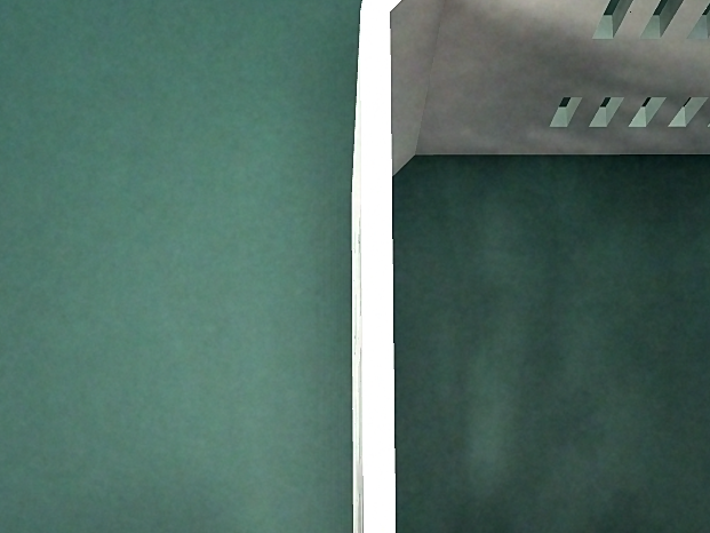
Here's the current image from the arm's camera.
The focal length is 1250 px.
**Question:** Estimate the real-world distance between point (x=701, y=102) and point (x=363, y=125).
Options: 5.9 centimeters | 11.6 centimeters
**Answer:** 5.9 centimeters

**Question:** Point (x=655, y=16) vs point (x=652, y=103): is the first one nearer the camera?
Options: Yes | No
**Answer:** Yes

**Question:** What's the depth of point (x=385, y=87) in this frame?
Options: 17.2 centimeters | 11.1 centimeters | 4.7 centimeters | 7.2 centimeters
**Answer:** 11.1 centimeters

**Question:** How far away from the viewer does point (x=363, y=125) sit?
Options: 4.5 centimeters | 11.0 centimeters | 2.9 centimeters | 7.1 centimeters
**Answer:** 11.0 centimeters

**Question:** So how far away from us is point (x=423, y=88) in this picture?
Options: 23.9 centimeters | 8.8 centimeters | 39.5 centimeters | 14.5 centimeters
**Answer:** 14.5 centimeters

